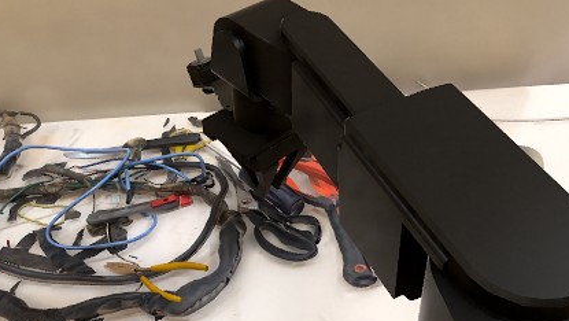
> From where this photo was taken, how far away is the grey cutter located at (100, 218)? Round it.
81 centimetres
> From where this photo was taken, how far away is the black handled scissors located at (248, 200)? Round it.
82 centimetres
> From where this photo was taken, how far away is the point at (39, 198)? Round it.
87 centimetres
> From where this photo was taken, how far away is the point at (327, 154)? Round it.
45 centimetres
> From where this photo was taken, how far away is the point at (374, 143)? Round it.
36 centimetres
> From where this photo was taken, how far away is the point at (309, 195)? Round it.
80 centimetres
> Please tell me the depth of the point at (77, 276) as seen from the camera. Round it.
74 centimetres
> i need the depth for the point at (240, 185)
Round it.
85 centimetres
